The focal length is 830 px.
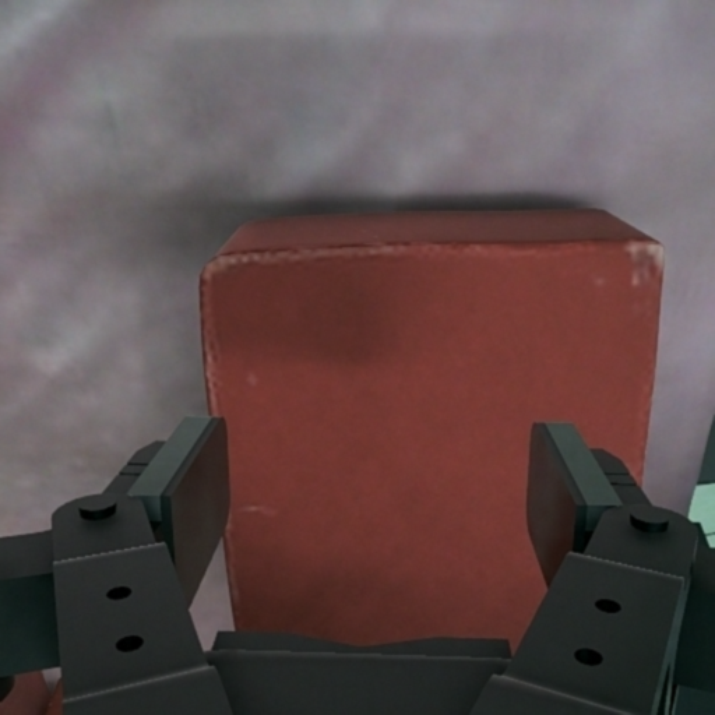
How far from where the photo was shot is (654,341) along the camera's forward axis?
21.9 centimetres

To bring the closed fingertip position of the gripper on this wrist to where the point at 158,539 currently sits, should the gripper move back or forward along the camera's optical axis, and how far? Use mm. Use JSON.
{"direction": "back", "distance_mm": 35}

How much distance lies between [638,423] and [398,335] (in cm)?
7.1

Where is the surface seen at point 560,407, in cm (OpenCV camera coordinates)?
(5.5, 1.4, 22.6)

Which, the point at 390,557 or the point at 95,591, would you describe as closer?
the point at 95,591

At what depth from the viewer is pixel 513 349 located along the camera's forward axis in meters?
0.221

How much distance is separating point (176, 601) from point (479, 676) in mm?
31

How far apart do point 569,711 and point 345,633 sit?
19.8 centimetres

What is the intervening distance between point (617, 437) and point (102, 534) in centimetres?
16.1

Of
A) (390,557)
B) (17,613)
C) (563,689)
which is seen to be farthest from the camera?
(390,557)

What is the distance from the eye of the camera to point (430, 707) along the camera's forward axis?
0.249 ft

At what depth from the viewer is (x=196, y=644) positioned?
0.075 meters

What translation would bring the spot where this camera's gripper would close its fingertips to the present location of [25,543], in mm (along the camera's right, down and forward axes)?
(-49, 4, -40)

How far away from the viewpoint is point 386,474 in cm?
23.3

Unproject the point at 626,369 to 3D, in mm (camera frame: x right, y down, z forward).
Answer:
(72, 3, 222)

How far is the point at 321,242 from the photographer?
0.219 metres

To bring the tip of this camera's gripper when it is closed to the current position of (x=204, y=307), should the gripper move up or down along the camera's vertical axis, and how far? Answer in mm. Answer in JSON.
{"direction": "up", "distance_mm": 35}

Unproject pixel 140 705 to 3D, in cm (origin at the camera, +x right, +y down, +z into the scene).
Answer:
(-1.7, 2.7, 6.3)

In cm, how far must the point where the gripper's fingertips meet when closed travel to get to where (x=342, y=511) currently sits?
8.8

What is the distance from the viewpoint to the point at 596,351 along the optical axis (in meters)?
0.220

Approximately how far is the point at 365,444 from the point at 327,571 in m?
0.043

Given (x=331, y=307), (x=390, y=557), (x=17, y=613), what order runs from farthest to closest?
(x=390, y=557) → (x=331, y=307) → (x=17, y=613)

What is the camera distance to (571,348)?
0.220 metres

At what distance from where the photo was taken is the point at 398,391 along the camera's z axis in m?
0.225

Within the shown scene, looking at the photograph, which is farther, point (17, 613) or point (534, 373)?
point (534, 373)

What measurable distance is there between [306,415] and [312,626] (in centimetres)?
6.9

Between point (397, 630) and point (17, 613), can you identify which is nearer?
point (17, 613)
